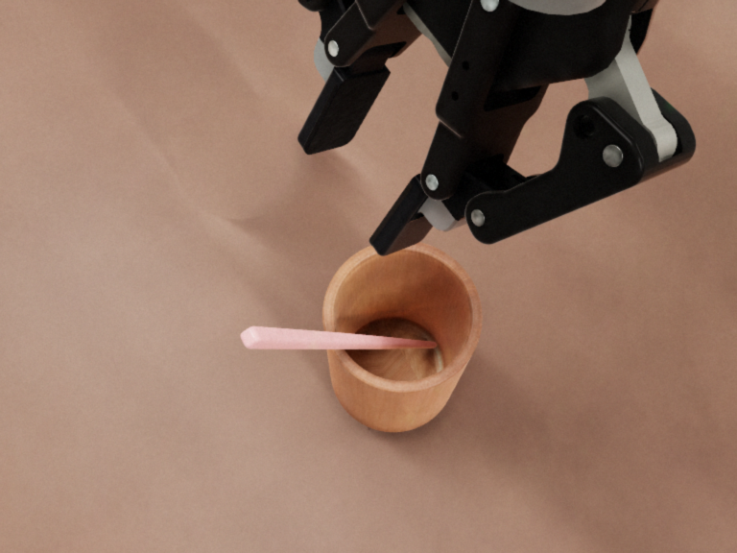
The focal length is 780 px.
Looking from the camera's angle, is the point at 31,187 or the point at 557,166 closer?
the point at 557,166

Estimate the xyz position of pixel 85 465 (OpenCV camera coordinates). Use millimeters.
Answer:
(-177, 118, 488)

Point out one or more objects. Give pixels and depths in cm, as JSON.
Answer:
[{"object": "pink chopstick", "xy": [316, 342], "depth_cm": 34.4}]

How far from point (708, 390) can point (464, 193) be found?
35.5cm

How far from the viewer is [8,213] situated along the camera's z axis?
54.6 cm

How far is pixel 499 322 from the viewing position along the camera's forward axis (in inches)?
20.59

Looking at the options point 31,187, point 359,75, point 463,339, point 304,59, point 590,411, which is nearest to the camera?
point 359,75

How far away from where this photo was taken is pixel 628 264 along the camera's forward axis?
538mm

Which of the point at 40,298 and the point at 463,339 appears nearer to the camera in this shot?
the point at 463,339

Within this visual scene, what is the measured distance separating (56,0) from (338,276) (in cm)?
37.9

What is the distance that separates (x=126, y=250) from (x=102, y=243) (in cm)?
1.8

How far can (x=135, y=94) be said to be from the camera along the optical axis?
1.905ft

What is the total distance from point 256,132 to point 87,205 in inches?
5.14

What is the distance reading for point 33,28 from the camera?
1.969ft

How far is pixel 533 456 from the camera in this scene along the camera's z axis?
0.493m

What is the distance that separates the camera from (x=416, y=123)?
1.886 feet

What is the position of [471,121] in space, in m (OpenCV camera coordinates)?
(0.028, -0.042, 0.209)

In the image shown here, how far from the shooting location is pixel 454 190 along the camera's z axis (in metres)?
0.228
